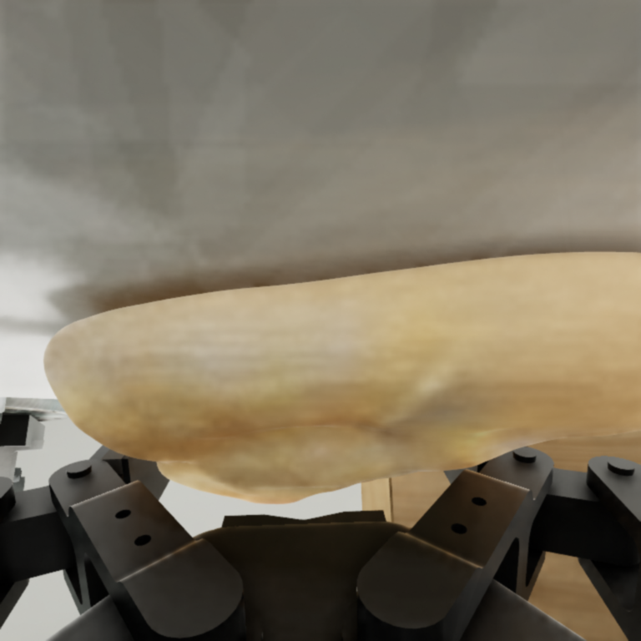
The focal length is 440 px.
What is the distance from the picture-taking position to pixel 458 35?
1.23 inches

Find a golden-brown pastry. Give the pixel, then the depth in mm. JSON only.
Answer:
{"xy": [402, 389], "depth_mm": 60}

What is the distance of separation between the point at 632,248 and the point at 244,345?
6.1cm

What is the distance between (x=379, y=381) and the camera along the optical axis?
0.059 m

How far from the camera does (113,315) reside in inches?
2.88

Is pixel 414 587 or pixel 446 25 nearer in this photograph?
pixel 446 25

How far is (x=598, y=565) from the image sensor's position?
94 mm

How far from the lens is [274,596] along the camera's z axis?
65 mm

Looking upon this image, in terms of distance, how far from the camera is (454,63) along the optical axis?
0.034m

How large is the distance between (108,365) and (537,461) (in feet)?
0.298

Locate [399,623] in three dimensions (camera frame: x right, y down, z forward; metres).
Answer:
(0.009, 0.035, 0.051)

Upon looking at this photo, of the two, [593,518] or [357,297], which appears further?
[593,518]

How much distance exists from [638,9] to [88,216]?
0.056 metres

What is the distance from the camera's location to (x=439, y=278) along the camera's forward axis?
0.061m

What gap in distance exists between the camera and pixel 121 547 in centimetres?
6.8

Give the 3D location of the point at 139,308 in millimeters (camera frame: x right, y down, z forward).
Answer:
(-29, -2, 72)
